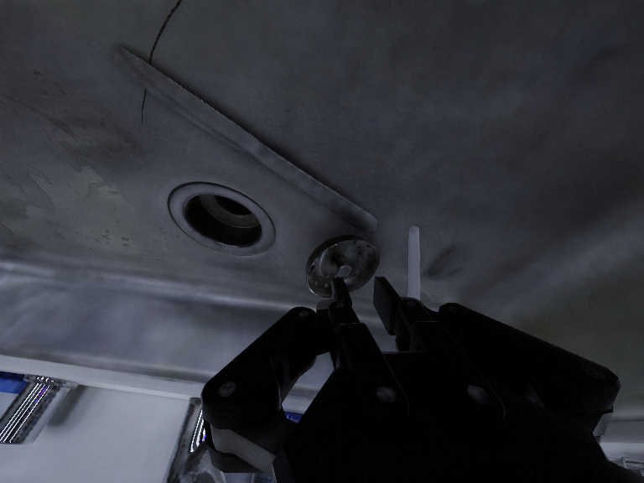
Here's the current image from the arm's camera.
Exercise: find the lateral displacement from the fingertips to the metal sink strainer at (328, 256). Report lengths in millimetres.
15 mm left
Exercise: find the lateral displacement from the fingertips to the utensil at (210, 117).
[A] 101 mm left [B] 101 mm right
A
Exercise: find the lateral displacement from the fingertips to the point at (241, 67).
[A] 73 mm right [B] 73 mm left
B
Exercise: find the lateral displacement from the fingertips to the point at (495, 291).
[A] 185 mm left [B] 185 mm right
B
Exercise: find the lateral displacement from the fingertips to the point at (100, 261).
[A] 324 mm right [B] 324 mm left
B
